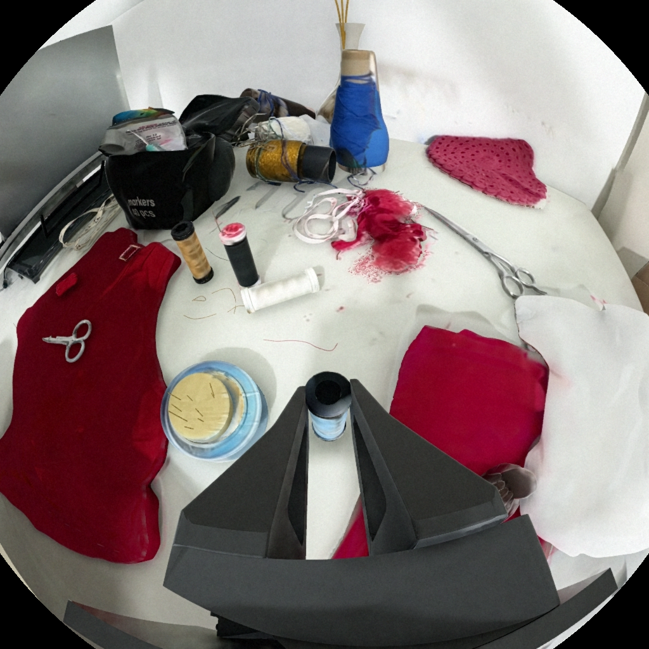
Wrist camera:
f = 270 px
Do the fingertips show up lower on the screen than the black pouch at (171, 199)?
Yes.
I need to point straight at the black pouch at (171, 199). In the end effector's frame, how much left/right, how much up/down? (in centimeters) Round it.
It's 16cm to the left and 8cm up.
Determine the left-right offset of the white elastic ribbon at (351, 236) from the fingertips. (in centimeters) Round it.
Something like 3cm to the right.
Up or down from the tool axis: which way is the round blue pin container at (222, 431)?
It's down.
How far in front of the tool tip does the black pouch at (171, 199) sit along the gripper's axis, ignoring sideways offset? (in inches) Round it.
Roughly 8in.
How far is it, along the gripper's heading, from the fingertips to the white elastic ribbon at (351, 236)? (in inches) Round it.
7in in the pointing direction.
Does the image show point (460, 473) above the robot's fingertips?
No.
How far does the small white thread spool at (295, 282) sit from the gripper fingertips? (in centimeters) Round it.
The gap is 11cm.
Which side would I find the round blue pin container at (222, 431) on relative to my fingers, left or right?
Left, as far as I can tell.
